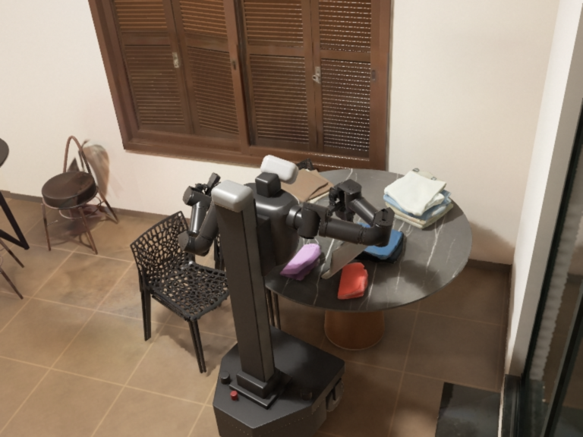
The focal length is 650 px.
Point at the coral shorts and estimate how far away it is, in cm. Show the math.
Position in the image: (349, 281)
Edge pixels: (340, 280), (368, 280)
Size in pixels = 368 - 340 = 28 px
True size ≈ 13.8 cm
Depth = focal length * true size / size in pixels = 650 * 13.8 / 28 = 320.4 cm
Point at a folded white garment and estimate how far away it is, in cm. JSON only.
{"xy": [421, 185], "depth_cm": 354.2}
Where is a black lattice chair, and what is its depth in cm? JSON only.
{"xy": [194, 318], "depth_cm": 350.5}
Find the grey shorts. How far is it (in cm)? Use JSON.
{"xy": [347, 254], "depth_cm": 310.9}
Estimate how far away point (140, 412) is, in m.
3.578
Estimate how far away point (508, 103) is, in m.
3.631
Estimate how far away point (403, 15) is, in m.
3.527
